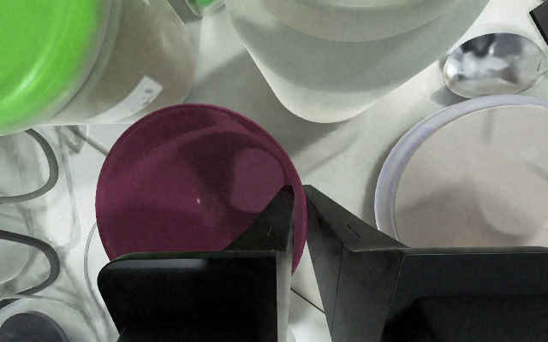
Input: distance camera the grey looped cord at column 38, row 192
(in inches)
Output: 8.2 inches from the camera.
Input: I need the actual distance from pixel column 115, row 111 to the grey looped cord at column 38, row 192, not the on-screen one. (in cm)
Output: ~12.7 centimeters
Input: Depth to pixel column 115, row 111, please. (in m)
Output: Close to 0.154 meters.
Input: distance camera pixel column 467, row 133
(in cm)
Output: Looks like 16.5 centimeters.
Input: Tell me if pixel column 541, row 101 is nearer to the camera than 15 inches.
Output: Yes.
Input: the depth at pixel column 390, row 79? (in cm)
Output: Estimated at 8.2 centimeters.
